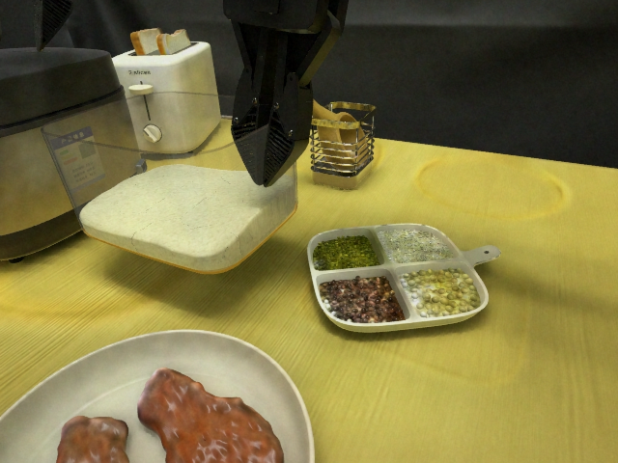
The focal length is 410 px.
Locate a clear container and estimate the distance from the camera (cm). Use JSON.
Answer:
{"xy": [136, 176], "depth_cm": 32.0}

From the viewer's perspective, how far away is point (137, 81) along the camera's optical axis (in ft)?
2.20

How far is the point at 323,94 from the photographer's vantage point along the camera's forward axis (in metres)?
0.93

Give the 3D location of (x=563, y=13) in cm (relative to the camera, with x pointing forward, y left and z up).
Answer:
(71.7, -44.5, 38.1)

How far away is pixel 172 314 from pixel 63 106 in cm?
25.9

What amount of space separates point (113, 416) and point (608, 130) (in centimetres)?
94.3

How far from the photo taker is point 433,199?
58.6cm

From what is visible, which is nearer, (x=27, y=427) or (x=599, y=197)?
(x=27, y=427)

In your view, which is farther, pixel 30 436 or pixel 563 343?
pixel 563 343

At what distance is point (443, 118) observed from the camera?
87.8cm

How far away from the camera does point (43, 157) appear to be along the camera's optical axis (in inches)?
17.11

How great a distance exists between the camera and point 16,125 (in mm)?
405

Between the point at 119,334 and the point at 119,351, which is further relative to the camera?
the point at 119,334

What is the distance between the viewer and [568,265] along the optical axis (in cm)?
44.6

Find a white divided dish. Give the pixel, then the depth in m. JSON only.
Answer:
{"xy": [463, 263], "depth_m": 0.424}

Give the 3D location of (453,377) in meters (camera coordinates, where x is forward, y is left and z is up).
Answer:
(0.327, -0.115, -0.116)

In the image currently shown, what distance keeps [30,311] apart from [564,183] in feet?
2.33

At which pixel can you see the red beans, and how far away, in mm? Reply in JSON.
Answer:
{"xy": [348, 287], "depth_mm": 407}

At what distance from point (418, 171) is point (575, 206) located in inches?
8.81

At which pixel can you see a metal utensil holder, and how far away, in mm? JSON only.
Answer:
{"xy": [337, 177], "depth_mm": 608}

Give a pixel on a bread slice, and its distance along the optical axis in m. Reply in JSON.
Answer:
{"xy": [178, 41], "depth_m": 0.757}

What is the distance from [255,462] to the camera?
0.25 meters
